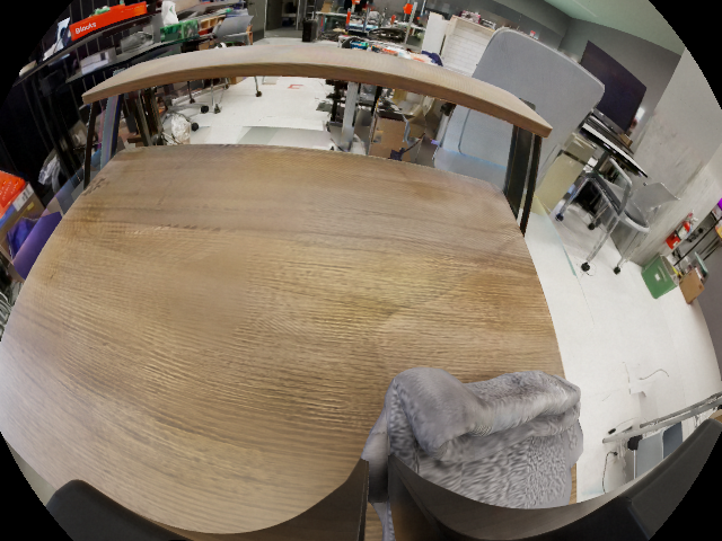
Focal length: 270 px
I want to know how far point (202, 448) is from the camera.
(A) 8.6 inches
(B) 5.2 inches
(B)

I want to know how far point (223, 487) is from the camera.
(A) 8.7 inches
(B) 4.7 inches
(B)

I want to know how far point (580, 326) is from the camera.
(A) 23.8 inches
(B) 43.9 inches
(B)

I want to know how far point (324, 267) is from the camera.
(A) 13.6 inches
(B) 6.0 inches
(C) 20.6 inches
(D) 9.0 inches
(D)

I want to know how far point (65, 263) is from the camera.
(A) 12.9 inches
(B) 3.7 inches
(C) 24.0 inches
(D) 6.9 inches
(D)

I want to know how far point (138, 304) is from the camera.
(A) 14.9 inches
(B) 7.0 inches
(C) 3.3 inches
(B)

